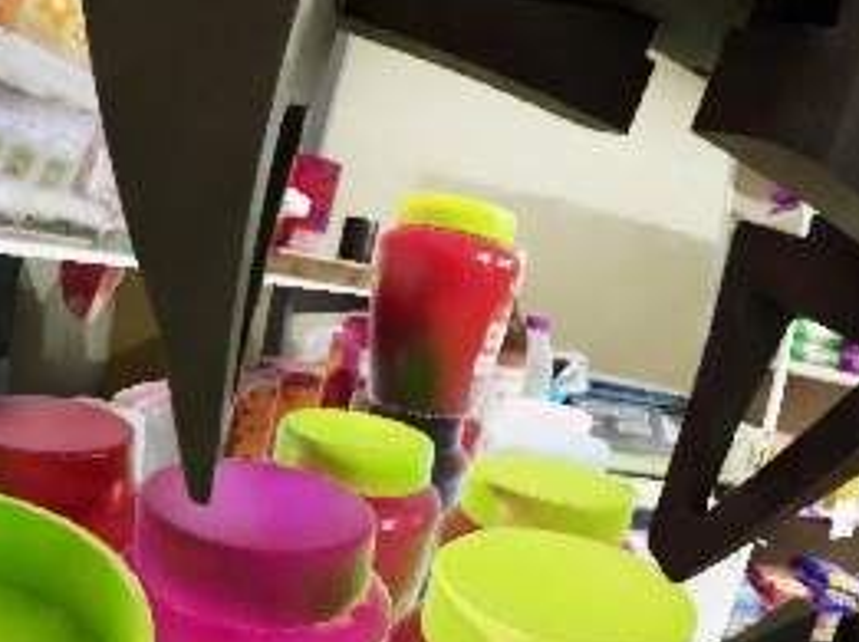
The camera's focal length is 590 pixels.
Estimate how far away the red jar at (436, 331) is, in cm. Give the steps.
Actual size ≈ 12.3 cm
Edges: (422, 414), (453, 231)
Size in pixels = sqrt((453 - 422)^2 + (414 - 231)^2) = 186 px
Depth = focal length * actual size / size in pixels = 590 * 12.3 / 186 = 39.0 cm
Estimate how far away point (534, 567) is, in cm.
17.8
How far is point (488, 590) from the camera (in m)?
0.157
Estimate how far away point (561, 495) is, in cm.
26.3
